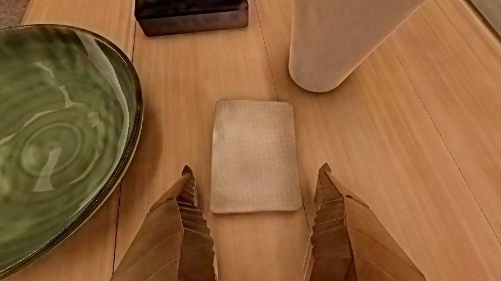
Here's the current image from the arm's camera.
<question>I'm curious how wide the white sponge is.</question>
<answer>3 in</answer>
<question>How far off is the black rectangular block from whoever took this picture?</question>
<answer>9 in</answer>
